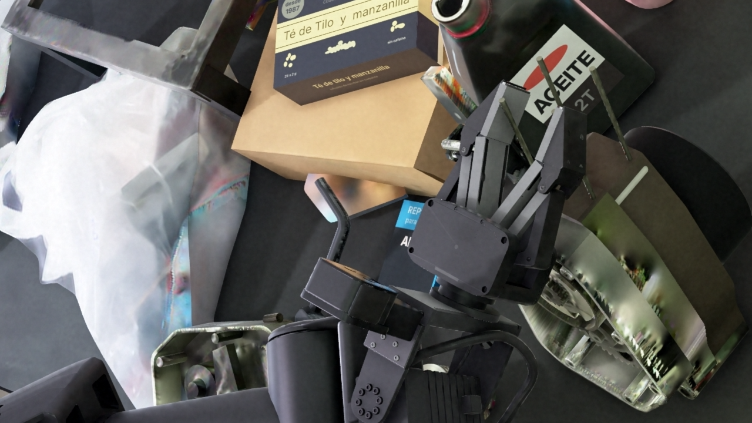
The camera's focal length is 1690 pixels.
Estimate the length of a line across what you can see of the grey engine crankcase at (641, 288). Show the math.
Actual size ~ 20.5 cm
Opposite edges: (610, 393), (687, 139)
Size in the image = sqrt((687 - 610)**2 + (393 - 139)**2) = 265 px
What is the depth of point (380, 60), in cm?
142.2
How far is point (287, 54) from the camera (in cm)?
148.4
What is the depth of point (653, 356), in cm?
117.7
